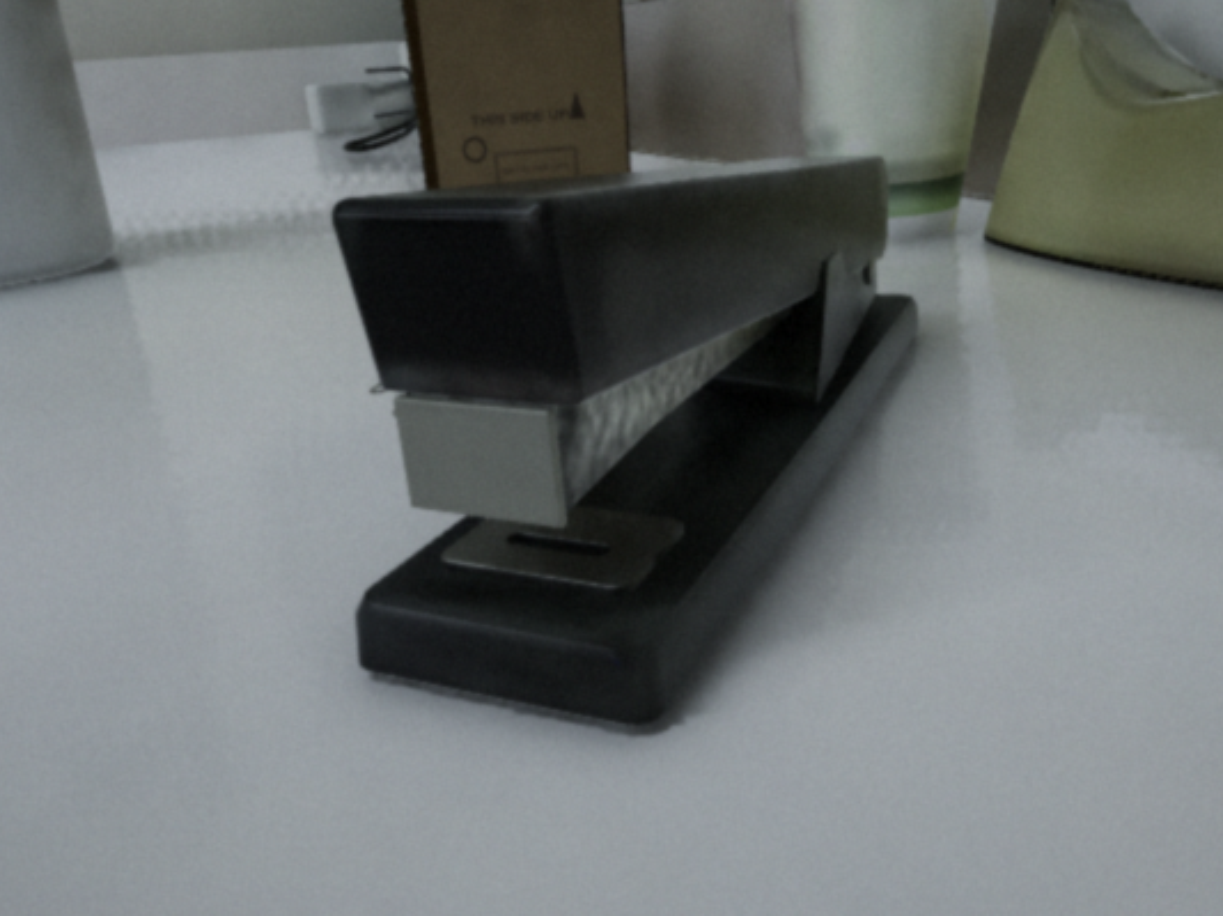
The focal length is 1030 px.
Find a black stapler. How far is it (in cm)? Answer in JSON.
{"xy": [696, 311], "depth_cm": 13.2}
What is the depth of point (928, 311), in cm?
27.2
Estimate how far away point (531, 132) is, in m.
0.33
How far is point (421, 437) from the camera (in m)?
0.11
